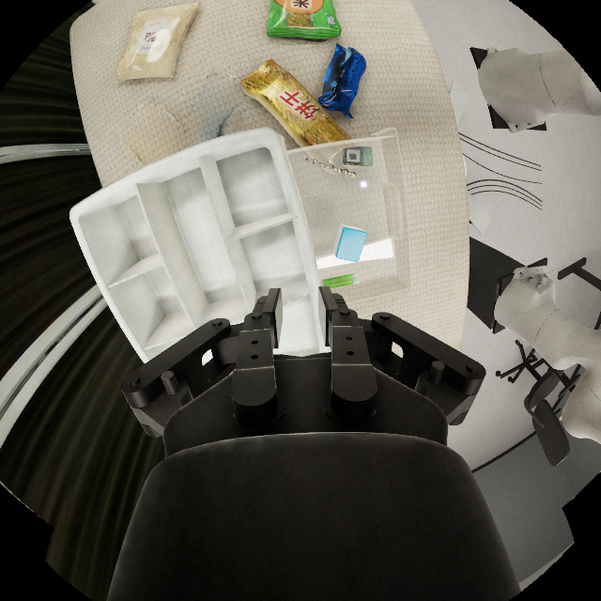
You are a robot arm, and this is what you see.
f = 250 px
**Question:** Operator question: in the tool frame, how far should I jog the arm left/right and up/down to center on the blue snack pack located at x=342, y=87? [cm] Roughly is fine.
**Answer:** right by 6, then up by 22

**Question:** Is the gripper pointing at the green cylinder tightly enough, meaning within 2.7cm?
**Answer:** nope

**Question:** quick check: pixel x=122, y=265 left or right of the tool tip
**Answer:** left

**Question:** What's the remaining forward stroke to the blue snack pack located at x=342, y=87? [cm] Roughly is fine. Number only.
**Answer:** 19

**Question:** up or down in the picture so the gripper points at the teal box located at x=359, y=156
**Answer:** up

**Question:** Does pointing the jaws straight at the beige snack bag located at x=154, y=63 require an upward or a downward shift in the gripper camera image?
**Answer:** up

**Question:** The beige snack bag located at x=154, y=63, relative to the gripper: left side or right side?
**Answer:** left

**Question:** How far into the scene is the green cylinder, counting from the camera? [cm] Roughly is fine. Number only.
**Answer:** 34

